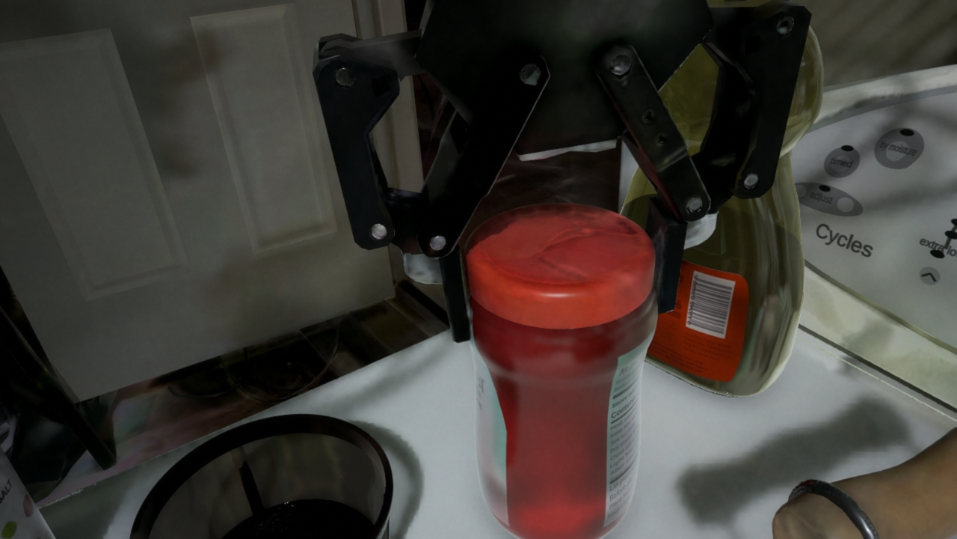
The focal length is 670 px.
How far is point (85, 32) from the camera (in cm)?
120.1
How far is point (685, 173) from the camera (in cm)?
20.5
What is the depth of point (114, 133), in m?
1.297
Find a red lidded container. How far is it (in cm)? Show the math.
Pixel: (560, 442)
Edge pixels: (474, 416), (640, 409)
Apparent size = √((640 − 474)² + (416 − 409)²) = 166 px
Actual size ≈ 6.3 cm
Distance from the camera = focal length × actual size ÷ apparent size = 670 × 6.3 ÷ 166 = 25.4 cm
